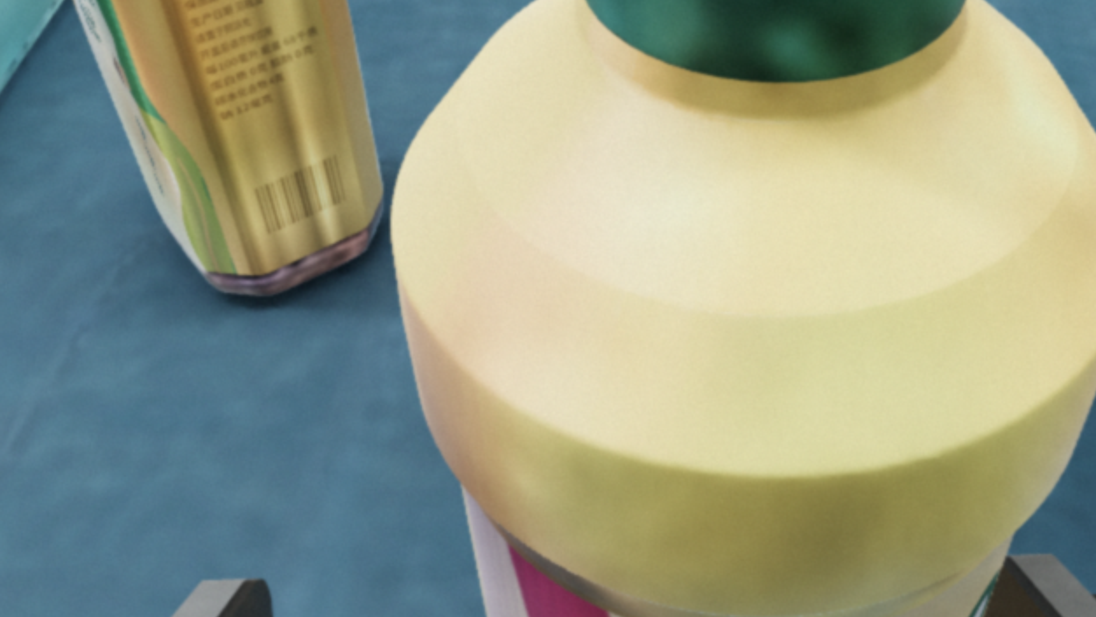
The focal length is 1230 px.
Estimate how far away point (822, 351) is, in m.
0.08
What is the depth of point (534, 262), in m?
0.09
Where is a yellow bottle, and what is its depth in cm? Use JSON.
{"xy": [639, 279], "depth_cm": 8.1}
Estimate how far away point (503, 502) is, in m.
0.10
